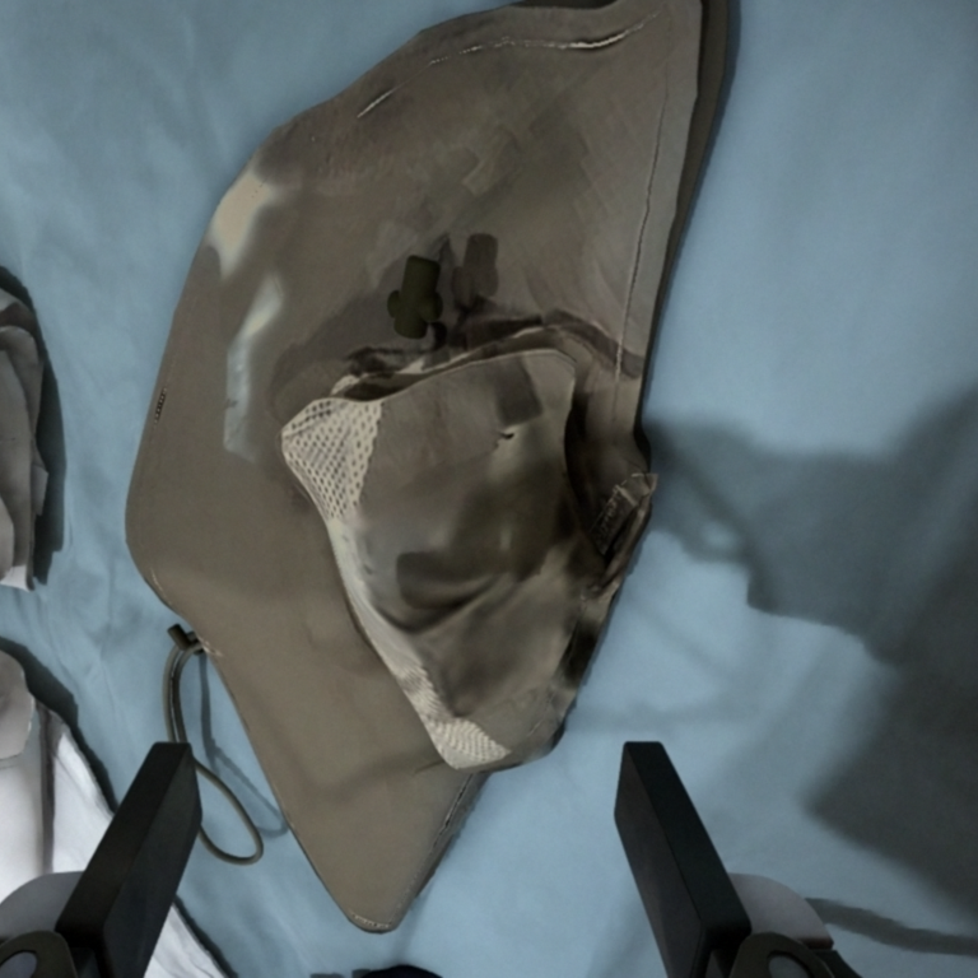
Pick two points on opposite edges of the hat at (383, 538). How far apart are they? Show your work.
True size ≈ 34.0 cm
Opposite edges: (326, 890), (470, 12)
Size in pixels = √((470 - 326)² + (890 - 12)²) = 890 px
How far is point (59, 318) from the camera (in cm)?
28.4
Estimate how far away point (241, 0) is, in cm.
19.3
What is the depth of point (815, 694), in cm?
17.1
